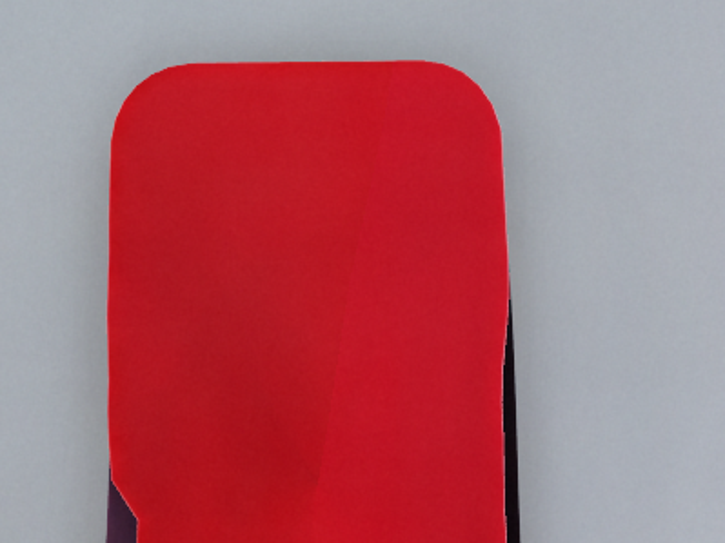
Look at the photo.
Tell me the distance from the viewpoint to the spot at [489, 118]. About 16.2 cm from the camera.
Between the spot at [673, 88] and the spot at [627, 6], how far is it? Just about 1.4 cm.
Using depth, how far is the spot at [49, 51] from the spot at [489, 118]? Somewhere around 6.4 cm.
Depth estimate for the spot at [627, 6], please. Roughly 19.0 cm.
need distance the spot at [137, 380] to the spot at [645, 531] That's roughly 7.1 cm.
